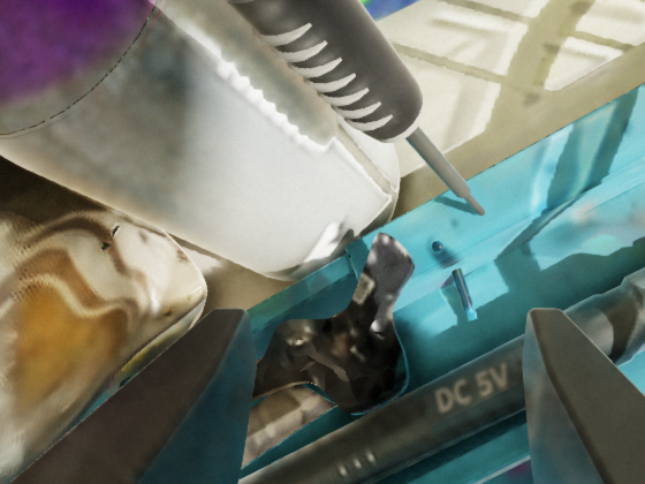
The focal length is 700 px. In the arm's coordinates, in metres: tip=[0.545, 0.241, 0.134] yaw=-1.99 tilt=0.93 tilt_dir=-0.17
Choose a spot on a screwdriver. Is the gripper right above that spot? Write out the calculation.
Screwdriver: pixel (289, 9)
Where the gripper would land: (461, 369)
Offset right in the image ≈ -0.001 m
Offset up in the image ≈ 0.031 m
Image right, in the arm's axes = (cos(yaw), sin(yaw)) = (cos(-1.99), sin(-1.99)) = (-0.407, -0.913)
Image up, in the arm's axes = (-sin(yaw), cos(yaw)) = (0.913, -0.407)
Move = offset right × image right + offset up × image up = -0.001 × (-0.407, -0.913) + 0.031 × (0.913, -0.407) = (0.029, -0.012) m
Target = tip + move = (0.545, 0.241) + (0.029, -0.012) = (0.574, 0.229) m
Distance to move = √(0.029² + (-0.012)²) = 0.031 m
Lined up (within 0.02 m)? 0.031 ≥ 0.02, so no
